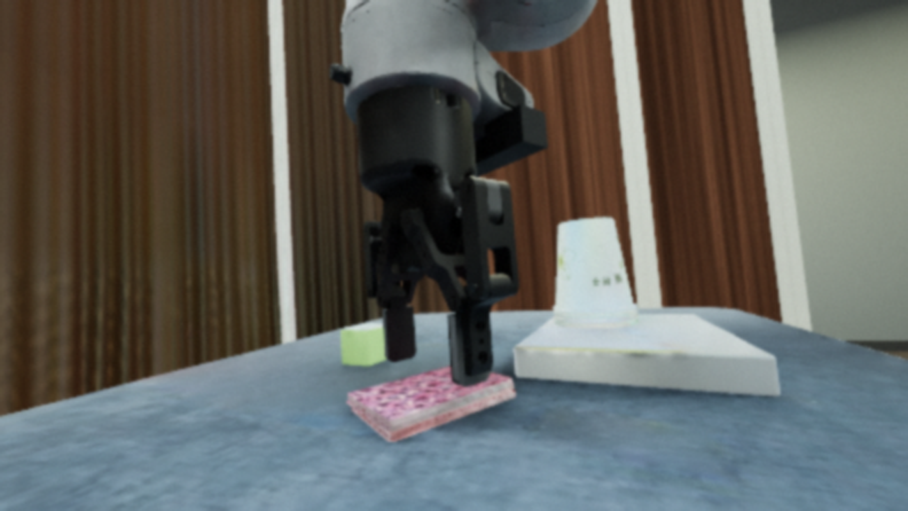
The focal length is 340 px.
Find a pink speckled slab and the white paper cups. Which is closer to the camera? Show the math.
Pink speckled slab: pixel (399, 432), depth ≈ 16.9 cm
White paper cups: pixel (579, 249), depth ≈ 32.6 cm
Depths: 16.9 < 32.6
Closer to the camera: pink speckled slab
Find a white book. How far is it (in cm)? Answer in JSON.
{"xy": [680, 350], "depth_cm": 21.6}
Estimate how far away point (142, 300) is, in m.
0.564
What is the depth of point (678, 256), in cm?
102.2
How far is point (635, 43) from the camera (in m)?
1.047
